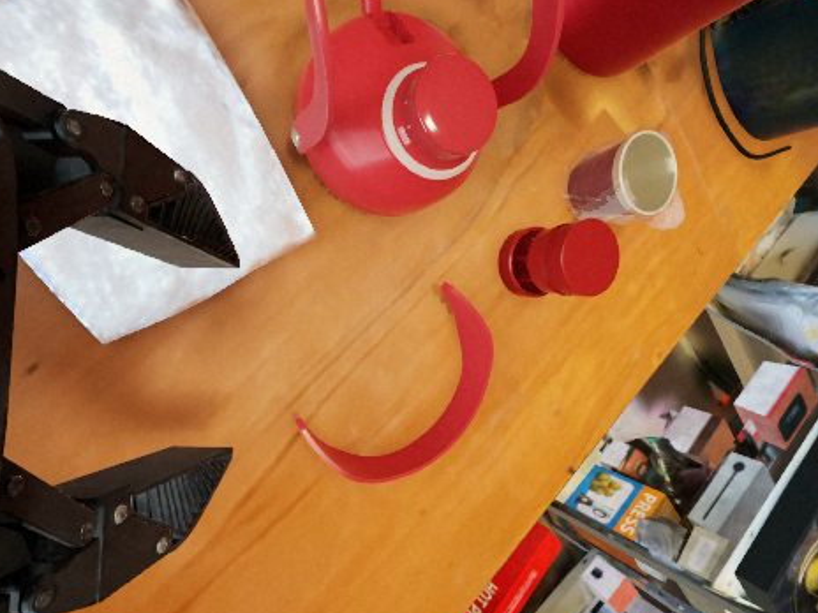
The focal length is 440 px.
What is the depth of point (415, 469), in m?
0.33
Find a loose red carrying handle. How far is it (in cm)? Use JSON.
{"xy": [475, 390], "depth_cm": 34.9}
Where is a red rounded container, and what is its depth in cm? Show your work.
Pixel: (341, 81)
Edge pixels: (291, 129), (426, 21)
Apparent size = sqrt((426 - 291)^2 + (129 - 21)^2) = 173 px
Physical size: about 11.0 cm
Depth = focal length * physical size / apparent size = 440 * 11.0 / 173 = 28.0 cm
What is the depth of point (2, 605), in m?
0.09
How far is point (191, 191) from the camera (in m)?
0.15
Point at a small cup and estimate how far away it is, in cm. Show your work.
Pixel: (616, 187)
Edge pixels: (614, 139), (625, 223)
Apparent size = sqrt((625 - 614)^2 + (223 - 139)^2) = 85 px
Physical size: about 6.7 cm
Depth = focal length * physical size / apparent size = 440 * 6.7 / 85 = 34.7 cm
